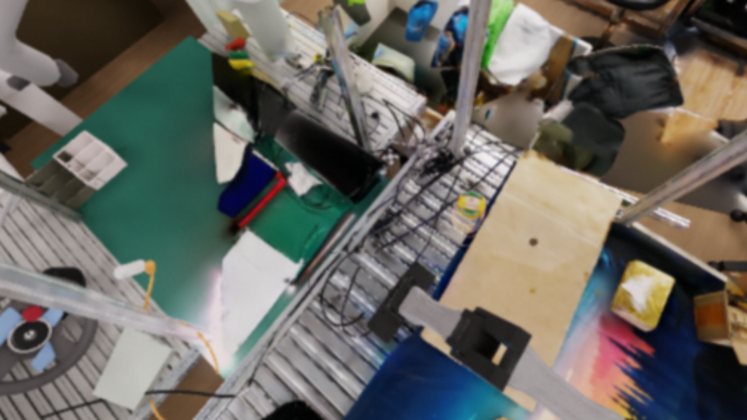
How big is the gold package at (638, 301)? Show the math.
Real size ~ 14.0 cm
Endpoints: (631, 321), (653, 267)
Size in the image = sqrt((653 - 631)**2 + (321 - 267)**2) = 58 px
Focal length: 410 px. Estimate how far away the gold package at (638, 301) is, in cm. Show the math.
Depth = focal length * real size / size in the image = 410 * 14.0 / 58 = 99.0 cm
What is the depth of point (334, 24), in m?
0.766
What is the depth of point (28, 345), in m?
0.935
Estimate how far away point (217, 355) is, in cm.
104.1
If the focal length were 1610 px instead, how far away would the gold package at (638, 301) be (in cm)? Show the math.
Depth = focal length * real size / size in the image = 1610 * 14.0 / 58 = 388.6 cm
